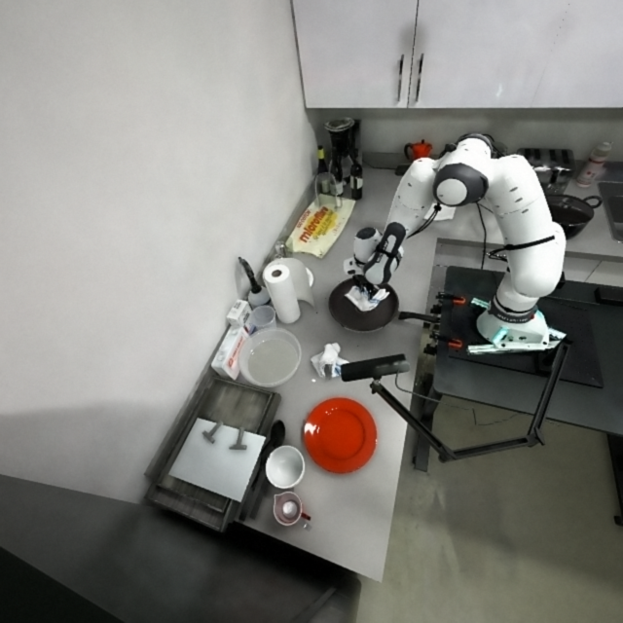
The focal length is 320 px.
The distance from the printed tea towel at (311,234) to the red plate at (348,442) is 1.16 meters.
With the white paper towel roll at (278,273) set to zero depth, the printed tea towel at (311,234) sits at 0.52 meters.
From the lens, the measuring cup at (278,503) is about 1.00 meters away.
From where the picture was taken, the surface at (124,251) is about 0.85 meters away.
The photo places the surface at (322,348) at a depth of 1.39 meters.
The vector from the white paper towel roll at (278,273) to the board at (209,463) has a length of 0.75 meters.
